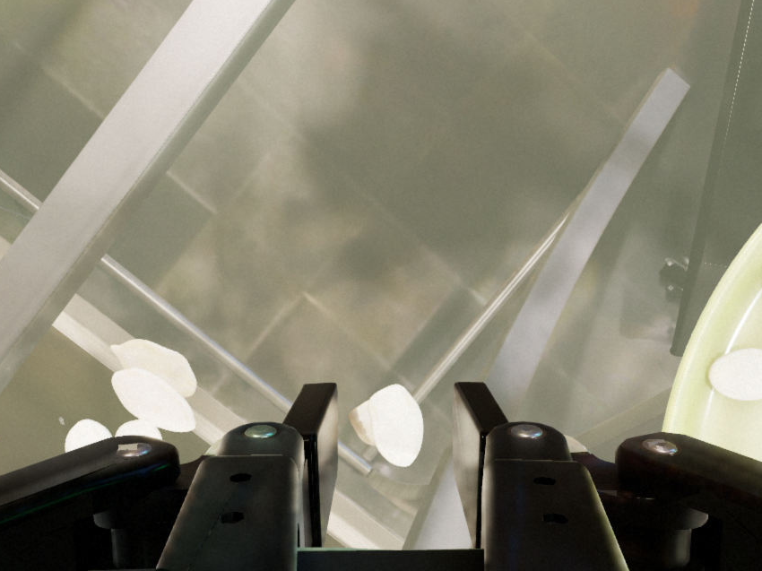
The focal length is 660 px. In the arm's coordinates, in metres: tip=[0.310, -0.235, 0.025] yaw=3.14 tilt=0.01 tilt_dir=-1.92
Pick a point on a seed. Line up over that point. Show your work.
Seed: at (396, 408)
Spot straight below the gripper: (395, 419)
Offset right in the picture ≈ 0.000 m
Offset up in the picture ≈ 0.003 m
Picture right, in the arm's axes = (cos(yaw), sin(yaw)) = (cos(3.14), sin(3.14)) = (-1.000, 0.002)
Picture up, in the arm's axes = (-sin(yaw), cos(yaw)) = (-0.002, -1.000)
Move = offset right · picture right + offset up · picture up = 0.000 · (-1.000, 0.002) + 0.003 · (-0.002, -1.000) = (0.000, -0.003) m
Target = tip + move = (0.310, -0.235) + (0.000, -0.003) = (0.310, -0.238) m
Length of the move = √(0.000² + (-0.003)²) = 0.003 m
Lined up to begin with (within 0.02 m)? 0.003 < 0.02, so yes
